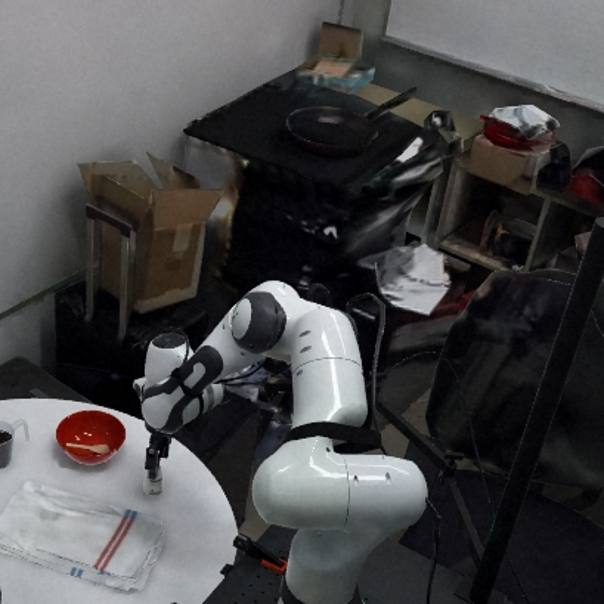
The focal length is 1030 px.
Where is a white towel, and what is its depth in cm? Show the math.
Pixel: (80, 530)
Edges: (4, 508), (156, 557)
Apparent size = sqrt((156 - 4)^2 + (557 - 508)^2) = 160 px
Physical size ≈ 35.1 cm
Depth = focal length * physical size / apparent size = 1030 * 35.1 / 160 = 226.0 cm
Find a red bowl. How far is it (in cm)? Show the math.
Pixel: (107, 429)
Edges: (56, 437), (125, 437)
Apparent size = 125 - 56 = 69 px
Physical size ≈ 15.9 cm
Depth = focal length * physical size / apparent size = 1030 * 15.9 / 69 = 237.3 cm
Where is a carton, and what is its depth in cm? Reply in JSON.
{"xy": [152, 272], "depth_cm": 298.8}
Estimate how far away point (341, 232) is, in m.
3.105
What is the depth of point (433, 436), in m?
2.859
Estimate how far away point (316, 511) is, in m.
1.451
